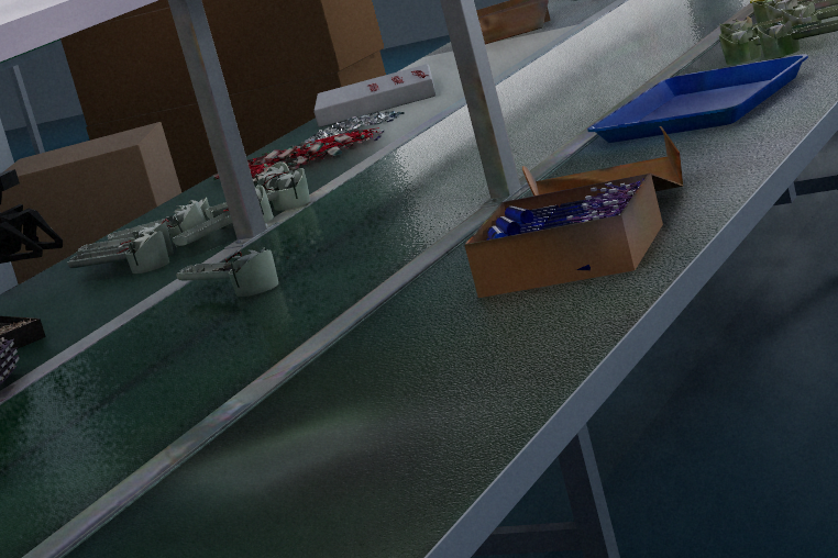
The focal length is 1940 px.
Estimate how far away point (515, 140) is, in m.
3.23
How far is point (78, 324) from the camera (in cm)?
277.8
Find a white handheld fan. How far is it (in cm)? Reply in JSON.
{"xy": [152, 247], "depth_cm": 300.2}
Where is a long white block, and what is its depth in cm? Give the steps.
Position in the image: (396, 91)
Endpoints: (314, 111), (432, 79)
Size in the image = √((432 - 314)² + (111 - 79)²) = 122 px
Physical size ≈ 24.7 cm
Distance from the camera = focal length · physical size / size in the image = 1940 · 24.7 / 122 = 392.8 cm
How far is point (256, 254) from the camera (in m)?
2.65
